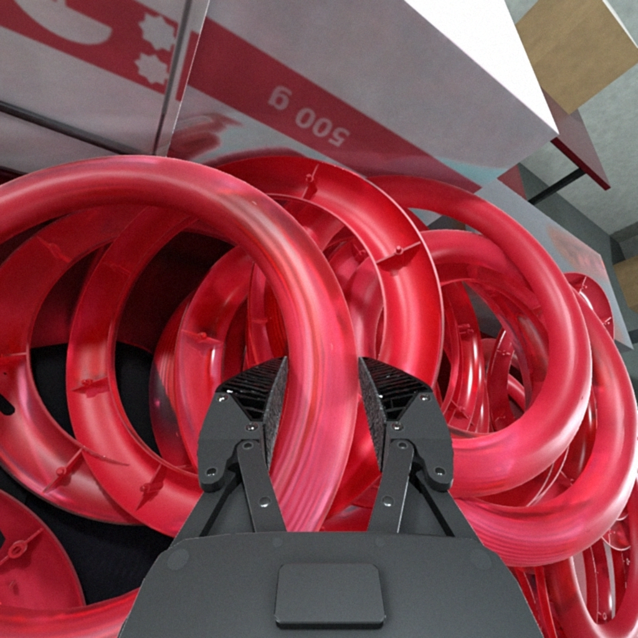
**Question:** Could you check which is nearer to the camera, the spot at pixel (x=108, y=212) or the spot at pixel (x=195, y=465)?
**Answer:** The spot at pixel (x=195, y=465)

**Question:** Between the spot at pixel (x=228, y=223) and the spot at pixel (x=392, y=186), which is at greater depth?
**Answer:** The spot at pixel (x=392, y=186)

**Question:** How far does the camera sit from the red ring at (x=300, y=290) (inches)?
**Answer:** 8.1 inches

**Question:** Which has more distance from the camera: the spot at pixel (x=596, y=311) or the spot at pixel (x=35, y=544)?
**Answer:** The spot at pixel (x=596, y=311)

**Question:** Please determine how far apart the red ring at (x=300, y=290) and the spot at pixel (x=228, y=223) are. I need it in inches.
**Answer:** 2.6 inches

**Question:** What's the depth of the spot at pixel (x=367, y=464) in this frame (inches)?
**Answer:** 9.2 inches

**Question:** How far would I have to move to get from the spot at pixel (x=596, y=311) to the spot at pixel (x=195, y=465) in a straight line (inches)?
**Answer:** 27.3 inches

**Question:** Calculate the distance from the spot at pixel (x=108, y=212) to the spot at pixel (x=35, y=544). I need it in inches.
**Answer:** 11.2 inches

